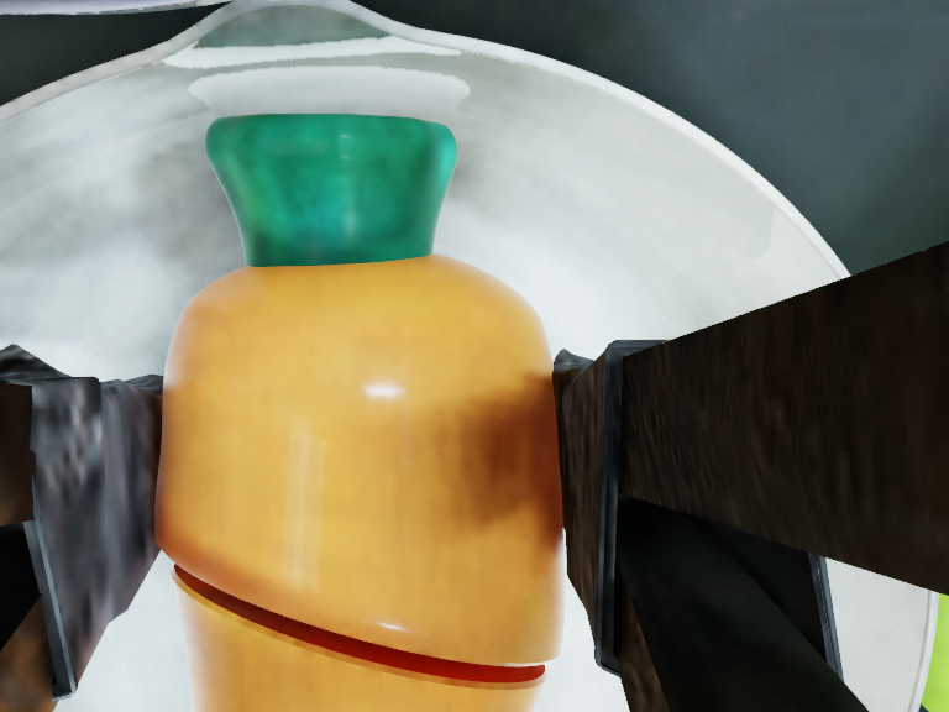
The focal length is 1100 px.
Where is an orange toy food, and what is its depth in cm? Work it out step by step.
Pixel: (321, 418)
Endpoints: (355, 638), (386, 116)
Span in pixels = √((386 − 355)² + (638 − 116)²) = 523 px
Physical span ≈ 3.9 cm
Distance = focal length × physical span / span in pixels = 1100 × 3.9 / 523 = 8.2 cm
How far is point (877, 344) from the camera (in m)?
0.036
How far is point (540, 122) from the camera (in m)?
0.109
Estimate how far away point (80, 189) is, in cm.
10.9
